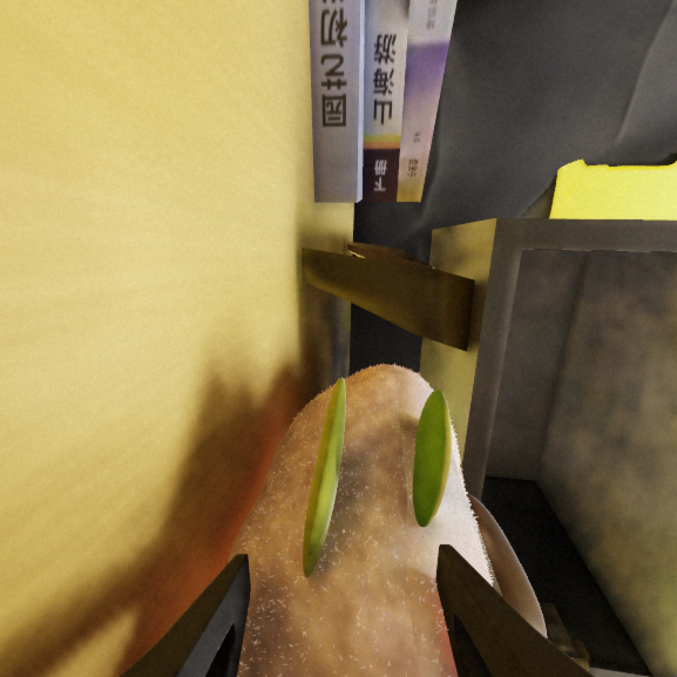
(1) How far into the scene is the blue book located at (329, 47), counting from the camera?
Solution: 0.232 m
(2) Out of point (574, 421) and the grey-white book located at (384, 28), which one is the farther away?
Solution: Point (574, 421)
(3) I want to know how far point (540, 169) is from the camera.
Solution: 0.704 m
